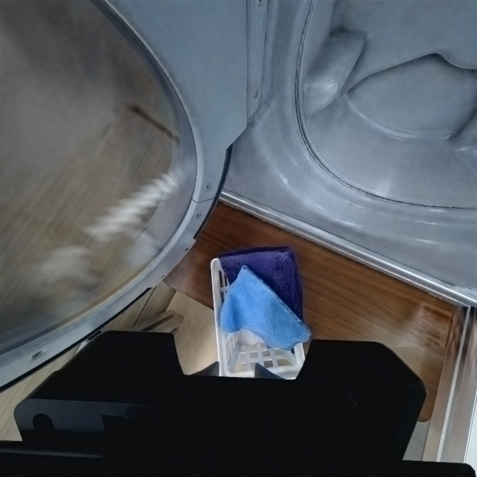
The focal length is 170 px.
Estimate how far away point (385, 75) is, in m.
0.17
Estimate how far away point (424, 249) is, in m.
0.18
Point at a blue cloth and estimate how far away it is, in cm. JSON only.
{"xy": [256, 305], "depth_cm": 20.5}
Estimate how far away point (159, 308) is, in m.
0.36
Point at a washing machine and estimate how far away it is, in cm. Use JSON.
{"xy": [406, 234], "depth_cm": 18.8}
